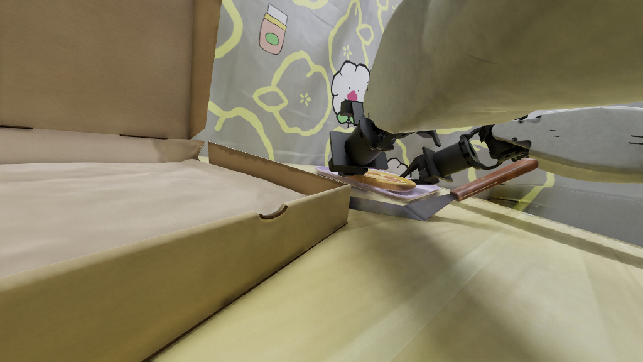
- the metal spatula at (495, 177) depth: 31 cm
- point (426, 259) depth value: 19 cm
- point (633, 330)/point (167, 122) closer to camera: Point (633, 330)
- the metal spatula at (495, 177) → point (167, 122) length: 46 cm
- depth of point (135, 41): 25 cm
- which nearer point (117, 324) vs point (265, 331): Point (117, 324)
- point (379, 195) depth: 40 cm
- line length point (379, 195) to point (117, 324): 37 cm
